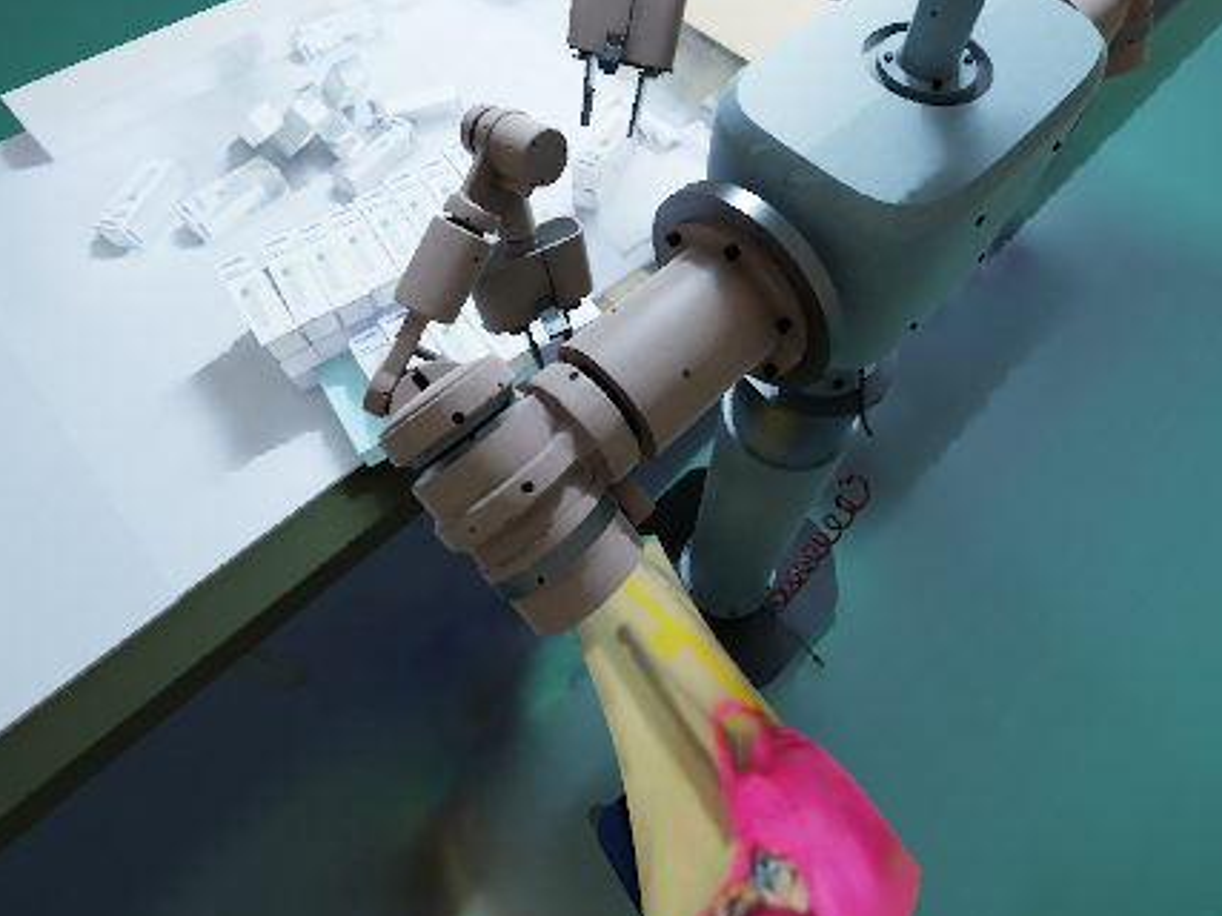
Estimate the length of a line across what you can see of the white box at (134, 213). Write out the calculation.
True span ≈ 16.0 cm
Opposite edges: (113, 243), (174, 161)
Span in pixels = √((174 - 113)² + (243 - 161)²) = 102 px
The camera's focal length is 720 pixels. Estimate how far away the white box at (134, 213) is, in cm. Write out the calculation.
Depth = focal length · true span / span in pixels = 720 · 16.0 / 102 = 112.9 cm
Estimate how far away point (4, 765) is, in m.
0.77
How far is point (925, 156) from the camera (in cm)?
44.9
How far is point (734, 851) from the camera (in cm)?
91.2
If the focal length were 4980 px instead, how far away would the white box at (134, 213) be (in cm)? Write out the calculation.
Depth = focal length · true span / span in pixels = 4980 · 16.0 / 102 = 781.2 cm
